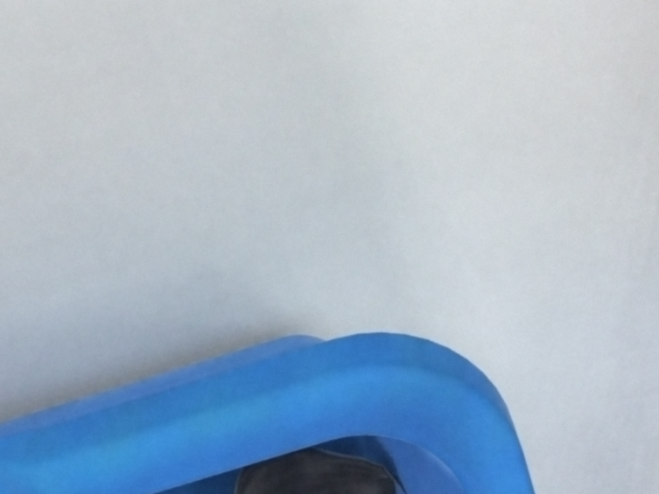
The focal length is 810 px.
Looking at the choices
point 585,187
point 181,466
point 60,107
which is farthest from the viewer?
point 585,187

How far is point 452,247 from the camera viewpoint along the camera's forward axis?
206 mm

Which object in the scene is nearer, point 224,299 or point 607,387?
point 224,299

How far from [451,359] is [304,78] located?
85 mm

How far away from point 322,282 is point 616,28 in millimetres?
95

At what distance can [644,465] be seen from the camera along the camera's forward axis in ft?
0.77

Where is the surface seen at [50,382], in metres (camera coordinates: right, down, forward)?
(-0.070, 0.034, 0.203)

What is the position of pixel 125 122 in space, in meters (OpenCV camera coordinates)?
(-0.047, -0.029, 0.186)

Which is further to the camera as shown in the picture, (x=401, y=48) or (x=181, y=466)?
(x=401, y=48)

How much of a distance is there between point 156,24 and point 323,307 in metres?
0.08

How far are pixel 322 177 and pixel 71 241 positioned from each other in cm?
6.2

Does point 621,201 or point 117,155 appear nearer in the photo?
point 117,155

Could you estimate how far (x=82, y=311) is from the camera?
0.20 meters

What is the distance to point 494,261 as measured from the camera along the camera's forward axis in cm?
20.9

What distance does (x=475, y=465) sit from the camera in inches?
5.16

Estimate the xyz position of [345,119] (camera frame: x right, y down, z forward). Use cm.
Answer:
(0.4, -3.0, 19.3)

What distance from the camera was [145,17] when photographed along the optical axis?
0.18 meters

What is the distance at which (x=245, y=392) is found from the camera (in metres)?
0.12

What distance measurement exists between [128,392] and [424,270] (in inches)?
3.11

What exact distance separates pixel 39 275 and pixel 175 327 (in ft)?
0.11

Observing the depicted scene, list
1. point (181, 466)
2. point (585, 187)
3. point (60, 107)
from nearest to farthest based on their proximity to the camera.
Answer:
point (181, 466)
point (60, 107)
point (585, 187)

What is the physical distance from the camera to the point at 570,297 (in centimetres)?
21.5

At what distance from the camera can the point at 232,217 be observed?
0.643 ft
